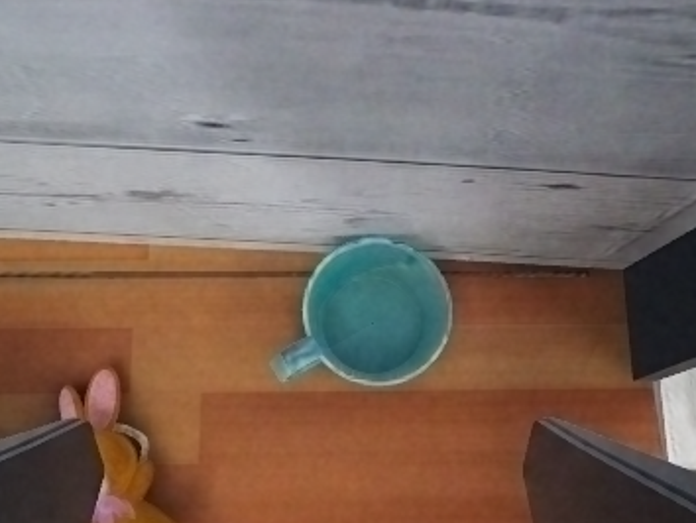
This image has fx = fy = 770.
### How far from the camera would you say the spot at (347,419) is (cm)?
The camera is 33.3 centimetres from the spot at (347,419).

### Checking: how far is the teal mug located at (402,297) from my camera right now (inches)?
Its depth is about 13.5 inches.

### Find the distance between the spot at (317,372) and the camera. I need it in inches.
It's about 13.3 inches away.

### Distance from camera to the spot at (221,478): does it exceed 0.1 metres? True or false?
true

